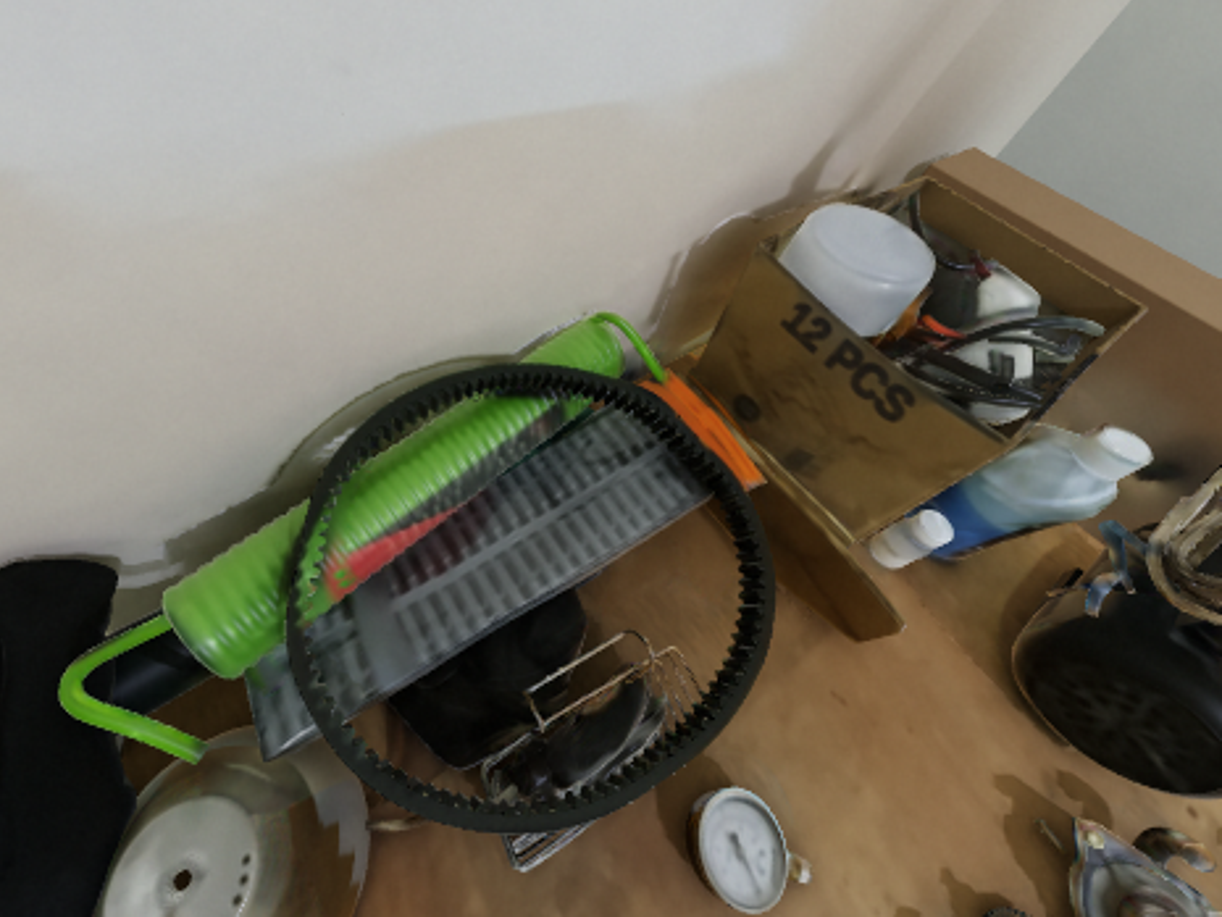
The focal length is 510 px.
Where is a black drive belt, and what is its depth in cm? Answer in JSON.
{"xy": [655, 411], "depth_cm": 35.6}
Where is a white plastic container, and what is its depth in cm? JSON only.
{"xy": [879, 285], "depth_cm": 33.9}
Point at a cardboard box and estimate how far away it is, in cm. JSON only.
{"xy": [826, 440], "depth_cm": 39.4}
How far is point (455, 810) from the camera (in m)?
0.230
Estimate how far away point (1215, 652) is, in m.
0.347
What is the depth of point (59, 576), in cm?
26.1
